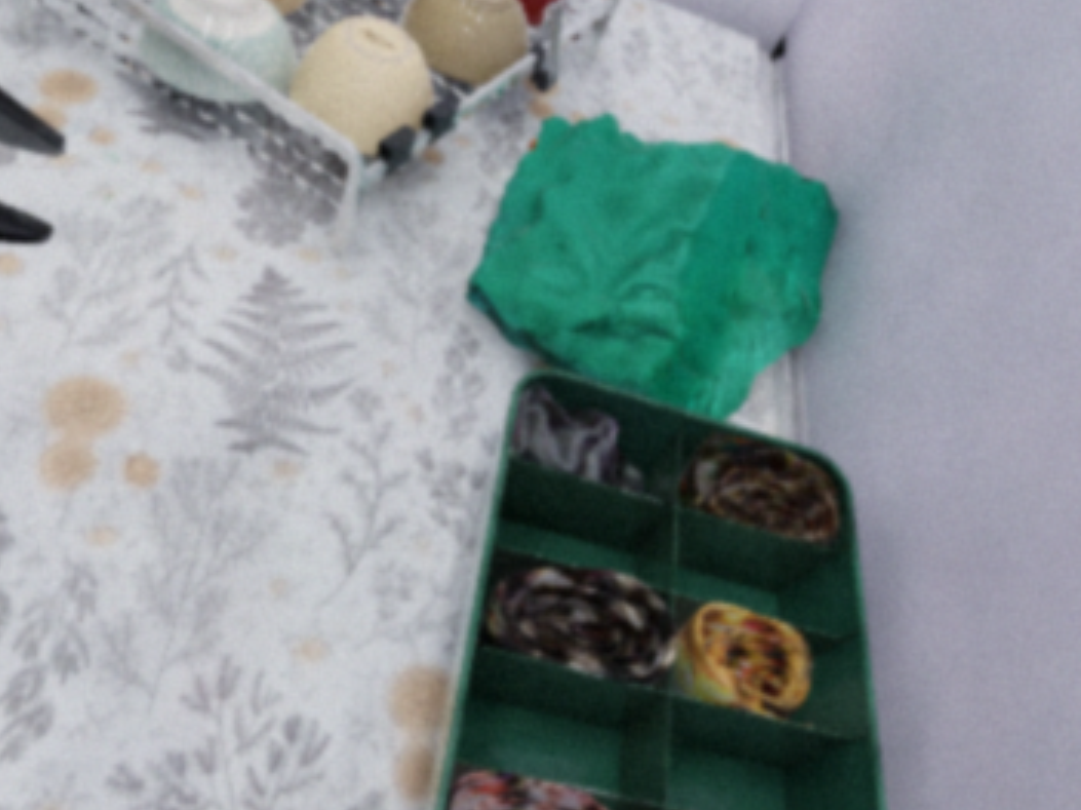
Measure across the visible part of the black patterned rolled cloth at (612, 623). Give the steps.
Real size ~ 10.5 cm
Endpoints: (493, 594), (677, 640)
Apparent size = sqrt((677 - 493)**2 + (640 - 594)**2) = 190 px
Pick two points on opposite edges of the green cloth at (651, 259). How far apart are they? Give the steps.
Real size ~ 28.4 cm
Endpoints: (499, 213), (818, 311)
Apparent size = sqrt((818 - 499)**2 + (311 - 213)**2) = 334 px
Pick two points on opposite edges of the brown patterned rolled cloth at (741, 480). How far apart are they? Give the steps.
Real size ~ 10.8 cm
Endpoints: (687, 464), (840, 509)
Apparent size = sqrt((840 - 687)**2 + (509 - 464)**2) = 159 px
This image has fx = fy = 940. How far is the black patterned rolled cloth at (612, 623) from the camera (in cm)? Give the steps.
Depth = focal length * real size / apparent size = 940 * 10.5 / 190 = 51.9 cm
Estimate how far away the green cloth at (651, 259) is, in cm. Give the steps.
Depth = focal length * real size / apparent size = 940 * 28.4 / 334 = 79.9 cm
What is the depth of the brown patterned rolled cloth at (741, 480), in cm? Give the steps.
Depth = focal length * real size / apparent size = 940 * 10.8 / 159 = 63.8 cm
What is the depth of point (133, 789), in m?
0.46
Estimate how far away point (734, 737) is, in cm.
54.2
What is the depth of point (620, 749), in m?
0.55
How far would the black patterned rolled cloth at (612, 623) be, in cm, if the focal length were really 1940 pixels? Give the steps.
Depth = focal length * real size / apparent size = 1940 * 10.5 / 190 = 107.2 cm
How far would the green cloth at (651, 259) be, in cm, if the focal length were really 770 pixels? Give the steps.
Depth = focal length * real size / apparent size = 770 * 28.4 / 334 = 65.5 cm
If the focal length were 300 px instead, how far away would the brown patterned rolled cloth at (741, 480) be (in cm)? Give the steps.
Depth = focal length * real size / apparent size = 300 * 10.8 / 159 = 20.4 cm
